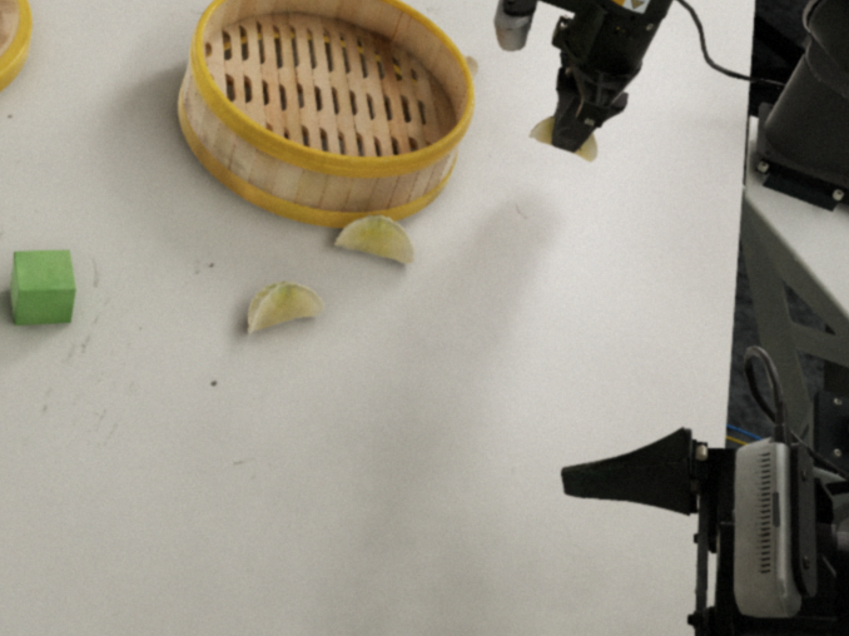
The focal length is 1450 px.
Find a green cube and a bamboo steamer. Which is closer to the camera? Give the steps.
Green cube: at (39, 293), depth ≈ 89.4 cm
Bamboo steamer: at (357, 15), depth ≈ 118.5 cm
Depths: 89.4 < 118.5
Closer: green cube
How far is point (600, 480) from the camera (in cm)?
77.7
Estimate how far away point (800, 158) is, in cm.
125.0
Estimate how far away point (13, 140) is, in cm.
102.5
